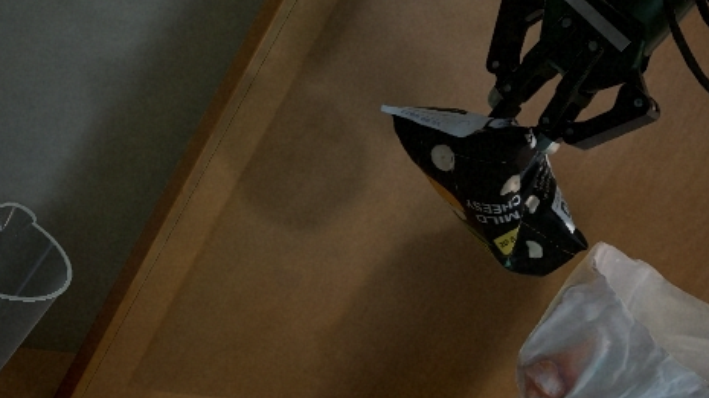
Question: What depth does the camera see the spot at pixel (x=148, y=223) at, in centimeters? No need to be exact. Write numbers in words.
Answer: eighty-seven centimetres

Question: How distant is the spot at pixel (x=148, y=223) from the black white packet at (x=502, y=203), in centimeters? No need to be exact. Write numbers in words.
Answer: twenty-nine centimetres

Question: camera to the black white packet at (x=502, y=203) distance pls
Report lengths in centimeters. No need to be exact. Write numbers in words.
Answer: seventy-three centimetres

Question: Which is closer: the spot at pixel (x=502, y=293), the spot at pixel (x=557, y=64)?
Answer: the spot at pixel (x=557, y=64)

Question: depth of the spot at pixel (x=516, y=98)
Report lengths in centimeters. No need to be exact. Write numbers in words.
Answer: seventy-five centimetres

